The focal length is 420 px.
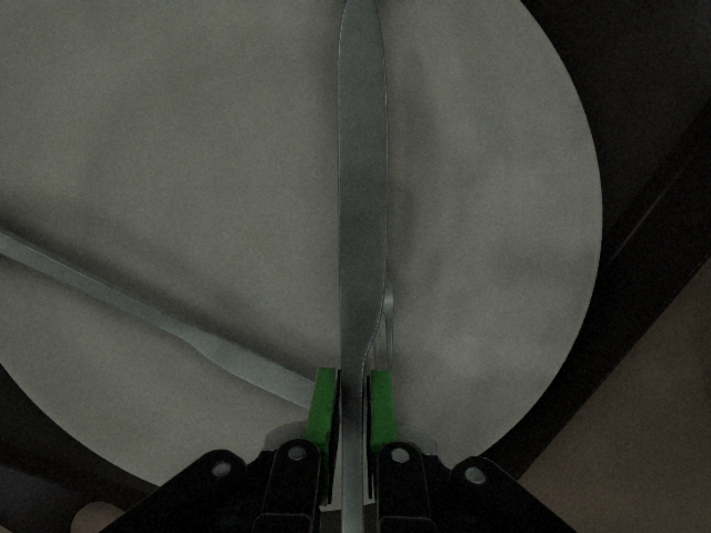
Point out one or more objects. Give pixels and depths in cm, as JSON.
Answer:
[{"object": "silver knife", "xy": [239, 354], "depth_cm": 18.3}]

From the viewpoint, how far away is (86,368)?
19.5 cm

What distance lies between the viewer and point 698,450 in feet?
0.74

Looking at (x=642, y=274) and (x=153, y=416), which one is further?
(x=153, y=416)

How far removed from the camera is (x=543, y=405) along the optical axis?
19.6 centimetres

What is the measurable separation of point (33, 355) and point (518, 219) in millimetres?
220

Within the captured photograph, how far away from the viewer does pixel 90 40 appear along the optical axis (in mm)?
147

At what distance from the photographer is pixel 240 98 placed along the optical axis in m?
0.16

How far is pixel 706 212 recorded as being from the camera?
0.16m

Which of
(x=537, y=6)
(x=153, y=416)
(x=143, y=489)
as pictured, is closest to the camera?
(x=537, y=6)

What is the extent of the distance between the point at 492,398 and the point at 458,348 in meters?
0.03

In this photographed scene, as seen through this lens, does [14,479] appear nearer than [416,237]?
No

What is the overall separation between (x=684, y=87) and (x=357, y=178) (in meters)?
0.14

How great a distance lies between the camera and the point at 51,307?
185 mm

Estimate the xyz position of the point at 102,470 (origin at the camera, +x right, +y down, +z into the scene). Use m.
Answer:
(-0.142, 0.114, 0.233)

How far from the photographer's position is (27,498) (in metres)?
0.22

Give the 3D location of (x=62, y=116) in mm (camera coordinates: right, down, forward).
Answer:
(-112, -57, 158)

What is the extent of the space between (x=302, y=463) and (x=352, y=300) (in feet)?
0.17
